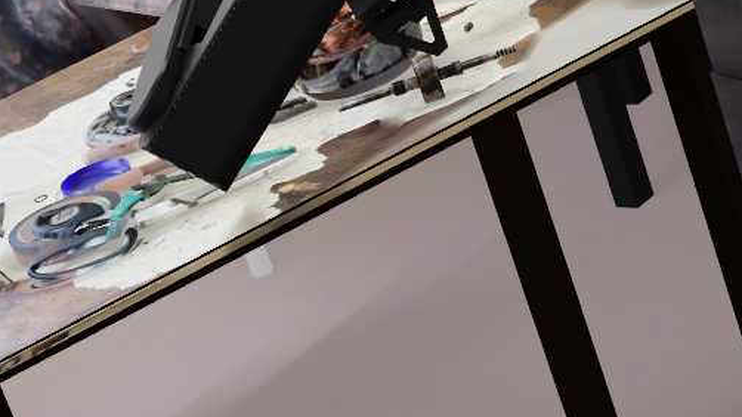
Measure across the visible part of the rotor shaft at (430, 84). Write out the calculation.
Actual size ~ 4.9 cm
Edge pixels: (413, 57), (440, 100)
Size in the image = sqrt((440 - 413)**2 + (100 - 57)**2) = 51 px
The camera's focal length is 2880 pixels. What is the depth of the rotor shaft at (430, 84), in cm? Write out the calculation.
Depth = focal length * actual size / size in the image = 2880 * 4.9 / 51 = 276.7 cm
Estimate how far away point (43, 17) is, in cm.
369.4
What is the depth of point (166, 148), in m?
2.450
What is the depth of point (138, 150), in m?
2.967
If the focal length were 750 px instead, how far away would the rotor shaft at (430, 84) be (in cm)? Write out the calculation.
Depth = focal length * actual size / size in the image = 750 * 4.9 / 51 = 72.1 cm
